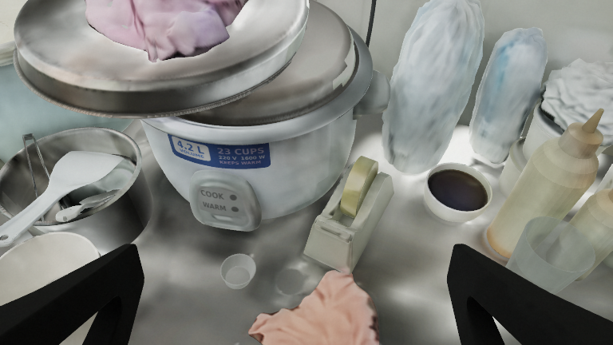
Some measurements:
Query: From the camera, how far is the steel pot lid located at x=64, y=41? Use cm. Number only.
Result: 49.2
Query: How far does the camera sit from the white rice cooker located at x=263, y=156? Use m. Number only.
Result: 0.539
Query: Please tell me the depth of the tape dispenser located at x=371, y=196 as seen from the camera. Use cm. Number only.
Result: 64.4
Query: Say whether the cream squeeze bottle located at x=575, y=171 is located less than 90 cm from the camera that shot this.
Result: yes
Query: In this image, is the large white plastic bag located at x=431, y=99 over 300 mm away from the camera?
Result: yes
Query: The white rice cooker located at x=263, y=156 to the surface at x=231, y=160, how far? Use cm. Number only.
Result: 4.3
